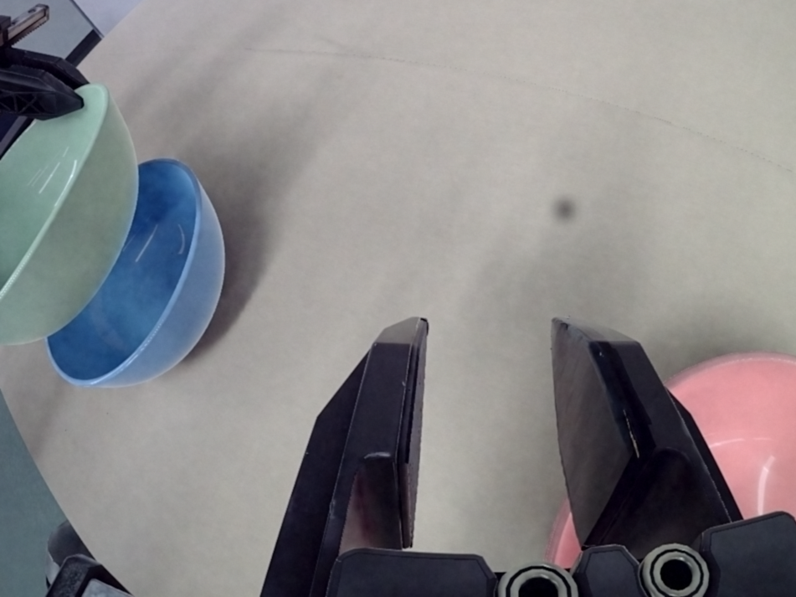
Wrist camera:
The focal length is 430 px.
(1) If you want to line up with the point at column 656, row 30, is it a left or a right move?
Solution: right
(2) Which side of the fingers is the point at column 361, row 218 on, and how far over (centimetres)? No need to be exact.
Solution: left: 6
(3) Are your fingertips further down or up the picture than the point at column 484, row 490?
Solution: up
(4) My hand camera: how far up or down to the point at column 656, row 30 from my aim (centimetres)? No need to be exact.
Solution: up: 11
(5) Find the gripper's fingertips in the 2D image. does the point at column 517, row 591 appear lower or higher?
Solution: lower
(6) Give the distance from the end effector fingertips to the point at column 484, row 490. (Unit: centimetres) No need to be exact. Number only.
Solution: 9
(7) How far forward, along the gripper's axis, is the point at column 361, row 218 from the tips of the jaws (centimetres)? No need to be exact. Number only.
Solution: 13
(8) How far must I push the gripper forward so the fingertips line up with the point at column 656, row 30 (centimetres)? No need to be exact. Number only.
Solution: 23
